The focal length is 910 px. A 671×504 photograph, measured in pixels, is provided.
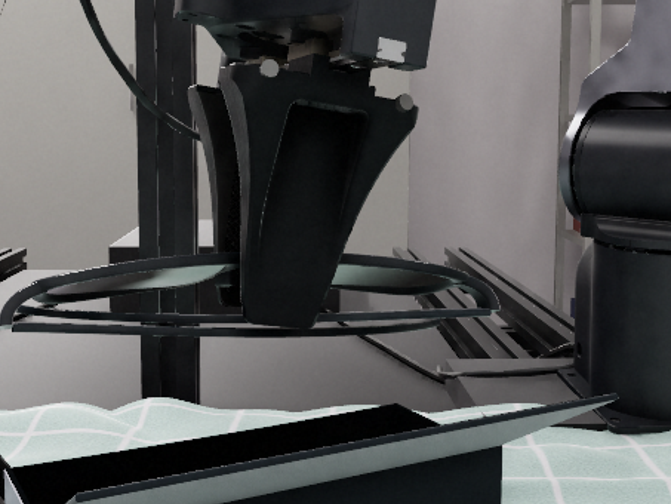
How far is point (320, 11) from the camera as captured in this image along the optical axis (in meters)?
0.23

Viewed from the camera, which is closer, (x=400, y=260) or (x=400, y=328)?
(x=400, y=260)

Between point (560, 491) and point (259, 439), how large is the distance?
0.407 feet

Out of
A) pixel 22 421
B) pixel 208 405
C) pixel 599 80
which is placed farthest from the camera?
pixel 208 405

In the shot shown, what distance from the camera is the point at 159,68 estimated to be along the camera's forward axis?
1.616 feet

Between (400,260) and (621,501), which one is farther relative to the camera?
(621,501)

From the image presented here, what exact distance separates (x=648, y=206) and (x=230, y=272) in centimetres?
24.6

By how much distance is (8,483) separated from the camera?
31.0 centimetres

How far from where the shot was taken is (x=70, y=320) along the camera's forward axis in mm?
885

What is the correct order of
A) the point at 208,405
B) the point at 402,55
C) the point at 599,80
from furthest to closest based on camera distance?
the point at 208,405
the point at 599,80
the point at 402,55

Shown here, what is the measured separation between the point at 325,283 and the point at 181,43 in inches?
10.28

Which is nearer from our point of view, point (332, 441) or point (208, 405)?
point (332, 441)

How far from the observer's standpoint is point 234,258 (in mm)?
267

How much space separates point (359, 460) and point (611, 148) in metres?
0.25

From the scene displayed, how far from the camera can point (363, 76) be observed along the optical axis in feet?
0.81

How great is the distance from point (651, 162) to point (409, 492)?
0.696ft

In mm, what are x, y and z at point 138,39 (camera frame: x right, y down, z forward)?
(-106, -114, 485)

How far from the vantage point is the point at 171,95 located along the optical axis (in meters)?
0.49

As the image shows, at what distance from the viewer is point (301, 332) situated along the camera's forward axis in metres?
0.28

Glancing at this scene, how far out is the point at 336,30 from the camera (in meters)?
0.24

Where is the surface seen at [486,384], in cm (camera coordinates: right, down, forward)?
(8.5, 7.4, 51.4)

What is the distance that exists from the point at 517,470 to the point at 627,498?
0.05m

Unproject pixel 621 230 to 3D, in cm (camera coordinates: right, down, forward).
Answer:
(14.2, -1.1, 45.2)
